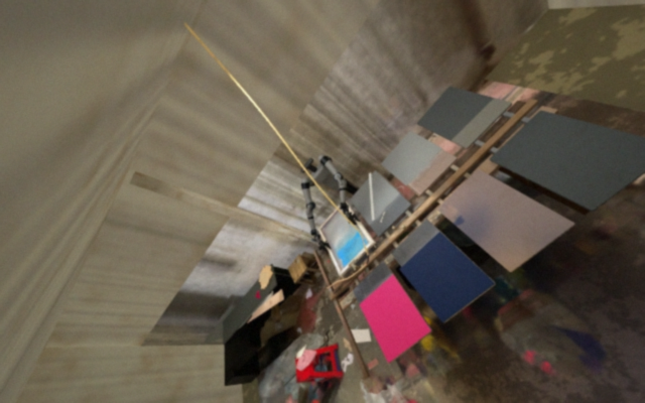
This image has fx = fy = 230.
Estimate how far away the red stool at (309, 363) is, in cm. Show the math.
Physical size ≈ 50.4 cm
Edge pixels: (295, 364), (335, 362)
Apparent size = √((335 − 295)² + (364 − 362)²) = 40 px
Depth = focal length × physical size ÷ apparent size = 230 × 50.4 ÷ 40 = 289.8 cm
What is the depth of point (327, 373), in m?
2.702
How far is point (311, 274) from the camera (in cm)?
376.6
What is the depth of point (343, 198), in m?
2.159
